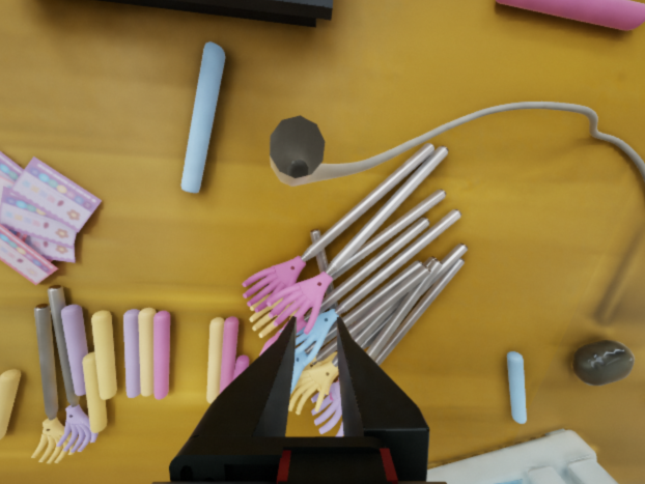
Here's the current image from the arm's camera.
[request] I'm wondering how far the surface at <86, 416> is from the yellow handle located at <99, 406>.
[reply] 0.030 metres
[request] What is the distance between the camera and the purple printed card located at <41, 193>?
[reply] 0.174 metres
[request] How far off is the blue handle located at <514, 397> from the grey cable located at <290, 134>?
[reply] 0.375 metres
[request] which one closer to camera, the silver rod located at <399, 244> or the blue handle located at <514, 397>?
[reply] the silver rod
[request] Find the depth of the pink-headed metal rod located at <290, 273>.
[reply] 0.188 metres
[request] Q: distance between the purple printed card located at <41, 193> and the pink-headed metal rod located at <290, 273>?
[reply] 0.207 metres
